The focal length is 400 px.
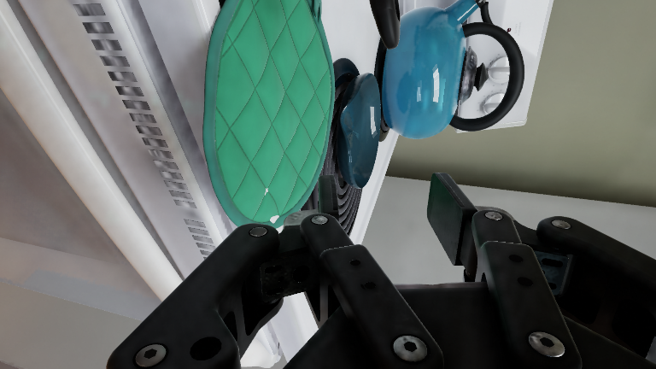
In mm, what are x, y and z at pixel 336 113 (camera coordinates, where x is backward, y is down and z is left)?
(-429, -76, -9)

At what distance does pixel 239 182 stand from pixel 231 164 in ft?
0.059

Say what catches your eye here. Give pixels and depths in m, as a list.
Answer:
- blue kettle (436, 35): 0.547 m
- kettle lid (471, 58): 0.587 m

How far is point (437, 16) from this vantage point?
0.563 m

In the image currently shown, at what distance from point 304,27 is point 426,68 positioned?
10.94 inches

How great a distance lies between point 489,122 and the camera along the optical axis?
0.615m

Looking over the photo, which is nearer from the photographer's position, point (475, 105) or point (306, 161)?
point (306, 161)

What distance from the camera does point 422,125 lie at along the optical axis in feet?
1.954

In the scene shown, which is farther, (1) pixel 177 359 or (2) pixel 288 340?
(2) pixel 288 340

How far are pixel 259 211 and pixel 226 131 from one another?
74 mm

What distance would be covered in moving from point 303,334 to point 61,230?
291 millimetres

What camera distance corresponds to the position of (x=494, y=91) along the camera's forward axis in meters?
0.755

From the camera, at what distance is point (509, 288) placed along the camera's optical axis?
0.087m

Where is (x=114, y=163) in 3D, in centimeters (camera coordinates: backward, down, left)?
(-32.8, -1.7, 17.4)

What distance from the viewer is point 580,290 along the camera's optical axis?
0.123 m

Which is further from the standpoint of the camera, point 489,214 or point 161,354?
point 489,214

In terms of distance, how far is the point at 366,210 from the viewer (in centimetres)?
64.3

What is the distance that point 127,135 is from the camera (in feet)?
0.950
